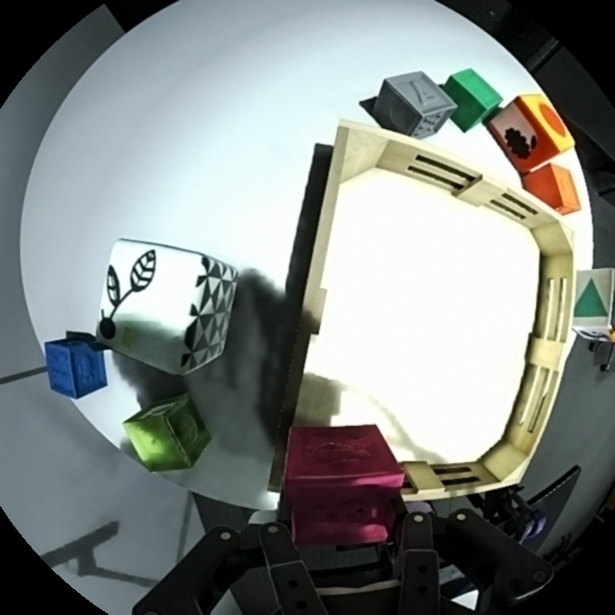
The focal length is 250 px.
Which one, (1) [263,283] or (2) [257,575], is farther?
(2) [257,575]

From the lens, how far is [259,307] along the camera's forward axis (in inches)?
8.42

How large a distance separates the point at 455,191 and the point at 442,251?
2.60 inches

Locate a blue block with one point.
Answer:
(74,356)

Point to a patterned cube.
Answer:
(177, 308)

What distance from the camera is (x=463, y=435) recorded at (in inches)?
8.37

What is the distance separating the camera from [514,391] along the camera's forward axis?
0.211 meters

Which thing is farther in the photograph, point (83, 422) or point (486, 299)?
point (83, 422)

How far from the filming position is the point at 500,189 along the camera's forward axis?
0.521 ft

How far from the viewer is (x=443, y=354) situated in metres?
0.210

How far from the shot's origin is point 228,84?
8.07 inches

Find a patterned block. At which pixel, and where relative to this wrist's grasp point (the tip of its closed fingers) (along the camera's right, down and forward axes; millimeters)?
[524,127], offset (227, -303, 36)

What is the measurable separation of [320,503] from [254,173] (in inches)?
9.93

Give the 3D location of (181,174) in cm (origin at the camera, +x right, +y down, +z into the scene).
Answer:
(-12.8, -13.5, 20.9)

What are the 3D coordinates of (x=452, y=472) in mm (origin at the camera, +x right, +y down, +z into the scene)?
(160, 182, 204)

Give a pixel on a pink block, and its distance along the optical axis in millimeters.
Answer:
(347, 468), 101 millimeters

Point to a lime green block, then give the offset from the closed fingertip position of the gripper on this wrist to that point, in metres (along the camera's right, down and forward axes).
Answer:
(177, 438), offset (-0.125, 0.009, 0.052)

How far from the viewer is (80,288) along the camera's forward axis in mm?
213

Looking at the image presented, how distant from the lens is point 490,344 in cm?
20.9

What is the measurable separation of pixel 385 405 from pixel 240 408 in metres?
0.134

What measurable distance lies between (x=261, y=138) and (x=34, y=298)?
0.389 meters

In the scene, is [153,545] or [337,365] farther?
[153,545]

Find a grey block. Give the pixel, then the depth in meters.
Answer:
(419, 101), 0.157 meters
